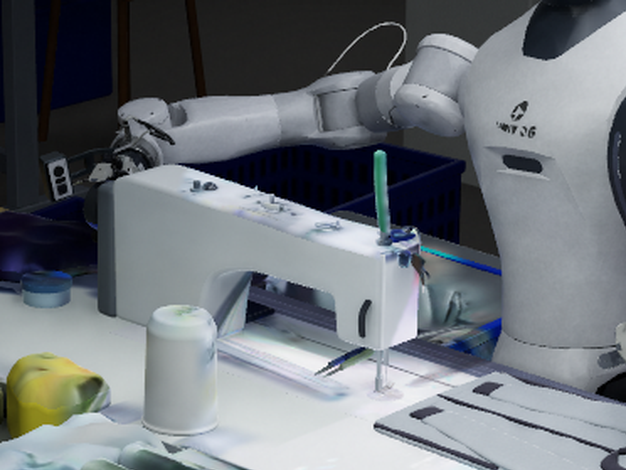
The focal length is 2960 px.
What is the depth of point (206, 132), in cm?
447.9
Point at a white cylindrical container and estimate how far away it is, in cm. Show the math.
Position in the image: (167, 351)
Edge pixels: (180, 305), (180, 436)
Span in the image = 436 - 305 = 131 px
Real span: about 17.2 cm
Depth = focal length * real span / span in the image = 2960 * 17.2 / 131 = 388.6 cm
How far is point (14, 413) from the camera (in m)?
3.959
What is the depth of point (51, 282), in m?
4.340
